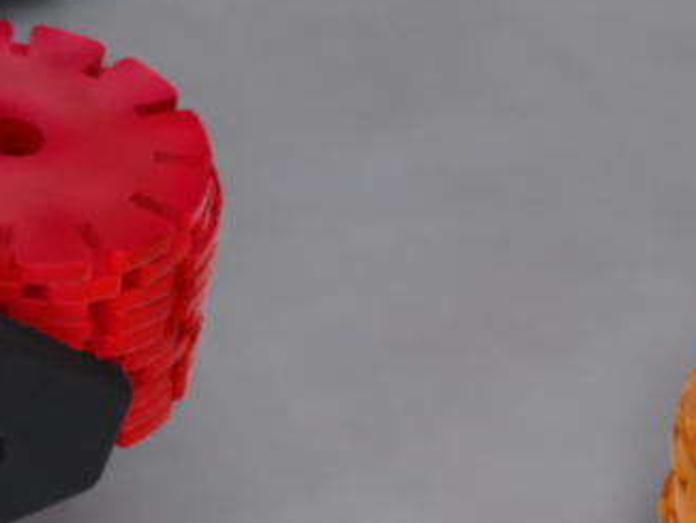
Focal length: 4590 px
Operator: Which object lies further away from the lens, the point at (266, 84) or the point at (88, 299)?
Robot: The point at (266, 84)
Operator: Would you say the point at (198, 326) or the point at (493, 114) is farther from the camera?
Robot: The point at (493, 114)
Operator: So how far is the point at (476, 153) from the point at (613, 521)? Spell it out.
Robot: Seven centimetres
